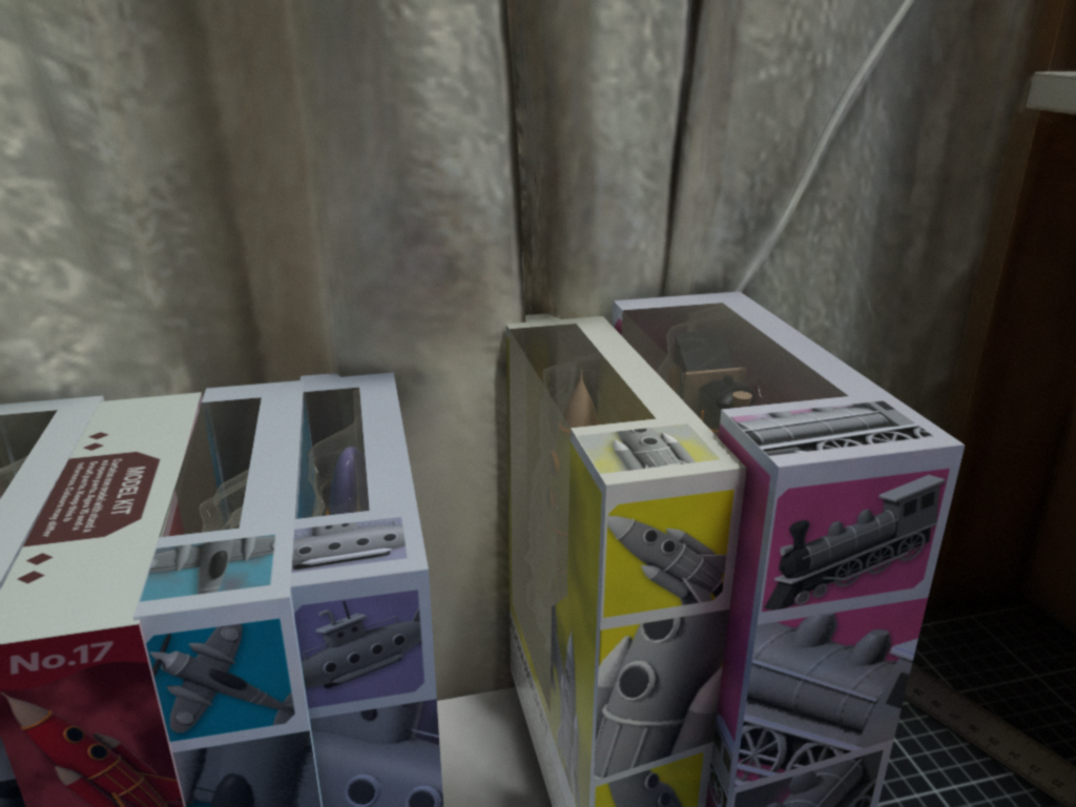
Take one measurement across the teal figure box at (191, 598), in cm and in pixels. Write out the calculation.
True span ≈ 4.0 cm
Edge pixels: (138, 601), (290, 594)
Apparent span = √((290 − 138)² + (601 − 594)²) = 152 px
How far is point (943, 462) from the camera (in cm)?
25.5
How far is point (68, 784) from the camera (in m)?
0.24
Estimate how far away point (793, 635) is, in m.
0.27
